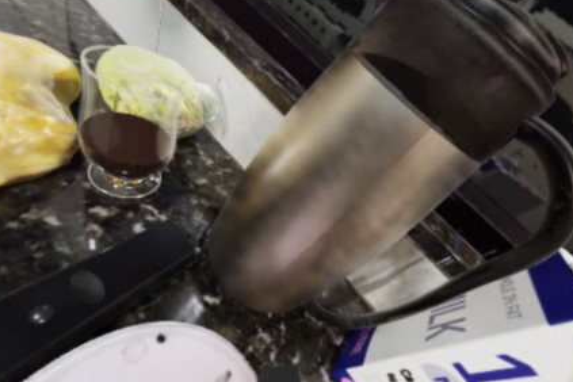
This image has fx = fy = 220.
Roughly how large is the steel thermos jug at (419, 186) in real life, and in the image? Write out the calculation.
Real size: about 22.2 cm
Edge pixels: (318, 321), (522, 50)
Size in the image = sqrt((522 - 318)^2 + (321 - 50)^2) = 339 px
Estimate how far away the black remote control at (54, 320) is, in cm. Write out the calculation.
Real size: about 4.7 cm
Edge pixels: (28, 283), (72, 346)
Size in the image = sqrt((72 - 28)^2 + (346 - 283)^2) = 77 px
Distance = focal length * real size / size in the image = 220 * 4.7 / 77 = 13.4 cm
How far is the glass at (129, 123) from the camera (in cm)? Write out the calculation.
Real size: about 12.9 cm
Edge pixels: (126, 197), (133, 51)
Size in the image = sqrt((133 - 126)^2 + (197 - 51)^2) = 146 px
Distance = focal length * real size / size in the image = 220 * 12.9 / 146 = 19.4 cm
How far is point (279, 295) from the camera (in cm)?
18.7
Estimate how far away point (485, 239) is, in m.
0.251
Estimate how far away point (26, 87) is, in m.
0.182
